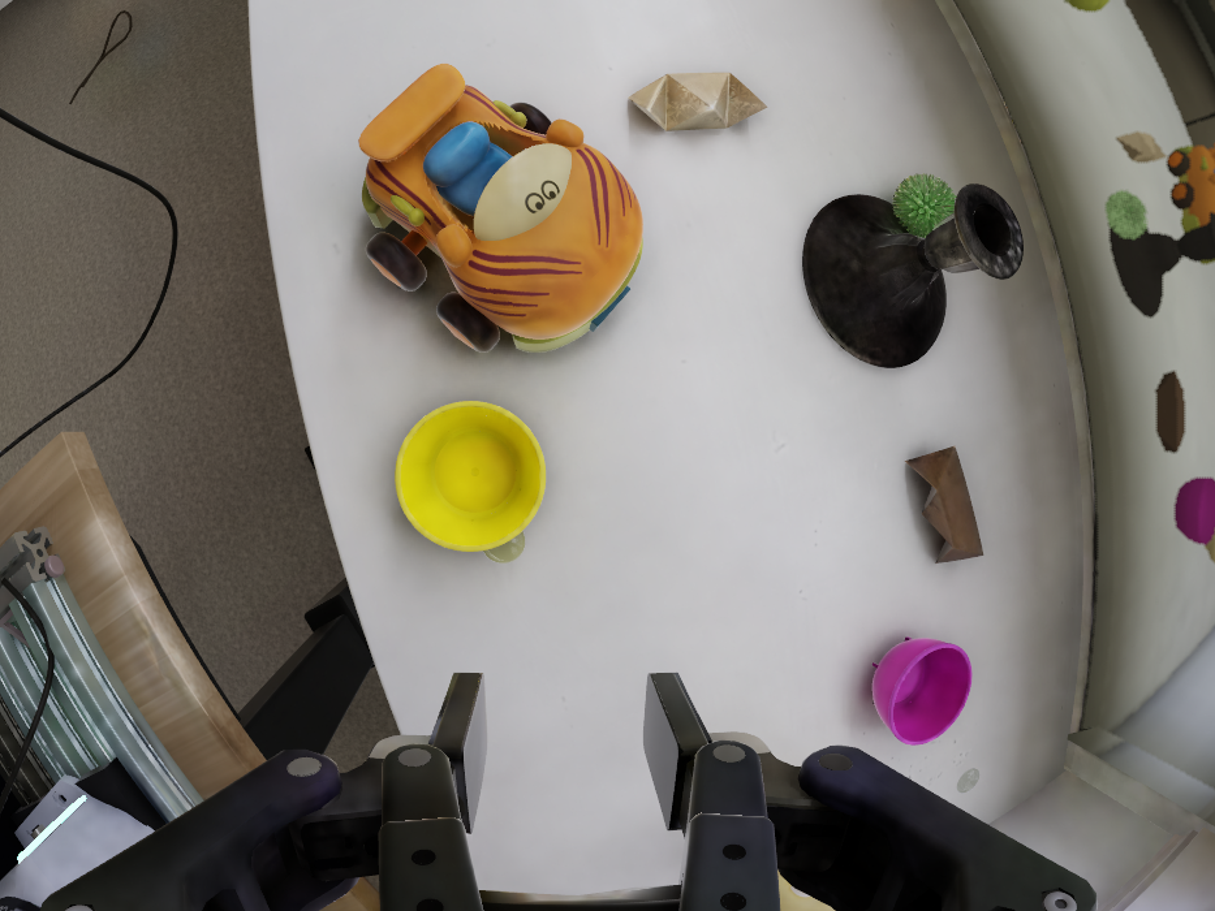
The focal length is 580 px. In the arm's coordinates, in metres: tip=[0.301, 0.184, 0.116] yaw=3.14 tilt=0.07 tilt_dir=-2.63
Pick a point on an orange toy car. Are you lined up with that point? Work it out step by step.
Orange toy car: pixel (461, 197)
Where the gripper would land: (544, 582)
Gap right in the image ≈ -0.033 m
Gap up in the image ≈ 0.160 m
Image right, in the arm's axes = (cos(yaw), sin(yaw)) = (cos(3.14), sin(3.14)) = (-1.000, 0.002)
Image up, in the arm's axes = (-sin(yaw), cos(yaw)) = (-0.002, -1.000)
Move = gap right * image right + gap up * image up = -0.033 * (-1.000, 0.002) + 0.160 * (-0.002, -1.000) = (0.033, -0.160) m
Target = tip + move = (0.301, 0.184) + (0.033, -0.160) = (0.334, 0.024) m
Length of the move = sqrt(0.033^2 + (-0.160)^2) = 0.163 m
Lined up (within 0.02 m)? 0.163 >= 0.02, so no
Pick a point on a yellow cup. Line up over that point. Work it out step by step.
Yellow cup: pixel (449, 461)
Where the gripper would land: (544, 582)
Gap right in the image ≈ -0.041 m
Gap up in the image ≈ 0.056 m
Image right, in the arm's axes = (cos(yaw), sin(yaw)) = (cos(3.14), sin(3.14)) = (-1.000, 0.002)
Image up, in the arm's axes = (-sin(yaw), cos(yaw)) = (-0.002, -1.000)
Move = gap right * image right + gap up * image up = -0.041 * (-1.000, 0.002) + 0.056 * (-0.002, -1.000) = (0.041, -0.056) m
Target = tip + move = (0.301, 0.184) + (0.041, -0.056) = (0.342, 0.128) m
Length of the move = sqrt(0.041^2 + (-0.056)^2) = 0.069 m
Lined up to begin with (within 0.02 m)? 0.069 >= 0.02, so no
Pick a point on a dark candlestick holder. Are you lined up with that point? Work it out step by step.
Dark candlestick holder: pixel (867, 280)
Where the gripper would land: (544, 582)
Gap right in the image ≈ 0.156 m
Gap up in the image ≈ 0.145 m
Image right, in the arm's axes = (cos(yaw), sin(yaw)) = (cos(3.14), sin(3.14)) = (-1.000, 0.002)
Image up, in the arm's axes = (-sin(yaw), cos(yaw)) = (-0.002, -1.000)
Move = gap right * image right + gap up * image up = 0.156 * (-1.000, 0.002) + 0.145 * (-0.002, -1.000) = (-0.156, -0.145) m
Target = tip + move = (0.301, 0.184) + (-0.156, -0.145) = (0.145, 0.039) m
Length of the move = sqrt((-0.156)^2 + (-0.145)^2) = 0.213 m
Lined up (within 0.02 m)? 0.213 >= 0.02, so no
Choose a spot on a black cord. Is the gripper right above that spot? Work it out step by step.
Black cord: pixel (7, 584)
Where the gripper would land: (544, 582)
Gap right in the image ≈ -0.353 m
Gap up in the image ≈ -0.016 m
Image right, in the arm's axes = (cos(yaw), sin(yaw)) = (cos(3.14), sin(3.14)) = (-1.000, 0.002)
Image up, in the arm's axes = (-sin(yaw), cos(yaw)) = (-0.002, -1.000)
Move = gap right * image right + gap up * image up = -0.353 * (-1.000, 0.002) + (-0.016) * (-0.002, -1.000) = (0.353, 0.015) m
Target = tip + move = (0.301, 0.184) + (0.353, 0.015) = (0.654, 0.199) m
Length of the move = sqrt(0.353^2 + 0.015^2) = 0.353 m
Lined up (within 0.02 m)? 0.353 >= 0.02, so no
